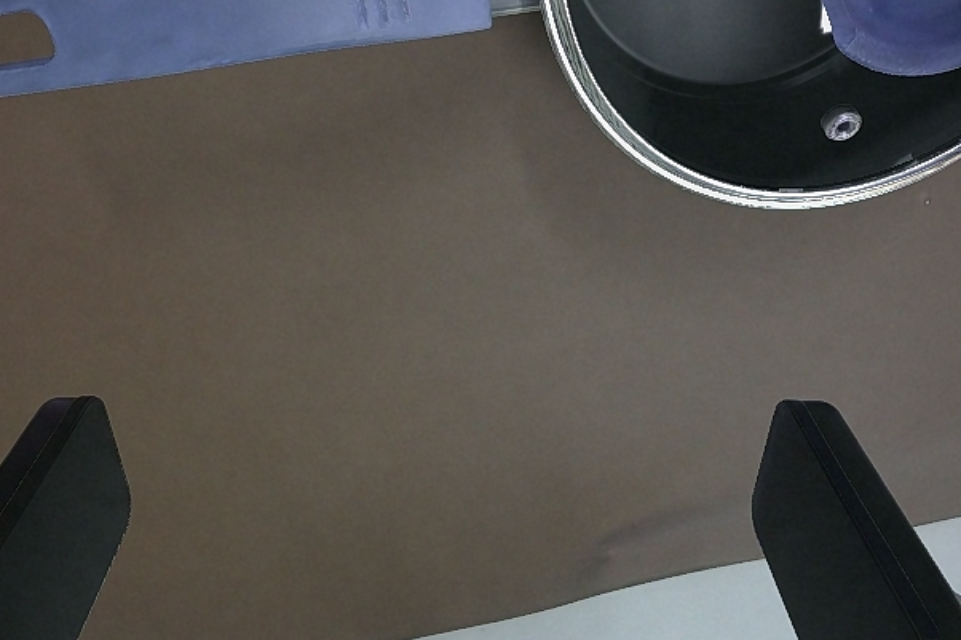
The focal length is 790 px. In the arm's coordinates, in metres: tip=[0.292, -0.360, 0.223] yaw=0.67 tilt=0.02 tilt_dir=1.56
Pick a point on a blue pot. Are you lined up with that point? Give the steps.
Blue pot: pixel (133, 11)
Where the gripper would land: (440, 37)
Offset right in the image ≈ -0.083 m
Offset up in the image ≈ 0.029 m
Image right, in the arm's axes = (cos(yaw), sin(yaw)) = (cos(0.67), sin(0.67)) = (0.784, 0.621)
Image up, in the arm's axes = (-sin(yaw), cos(yaw)) = (-0.621, 0.784)
Move = offset right · image right + offset up · image up = -0.083 · (0.784, 0.621) + 0.029 · (-0.621, 0.784) = (-0.083, -0.029) m
Target = tip + move = (0.292, -0.360) + (-0.083, -0.029) = (0.209, -0.389) m
Length of the move = √((-0.083)² + (-0.029)²) = 0.088 m
Lined up (within 0.02 m)? 0.088 ≥ 0.02, so no
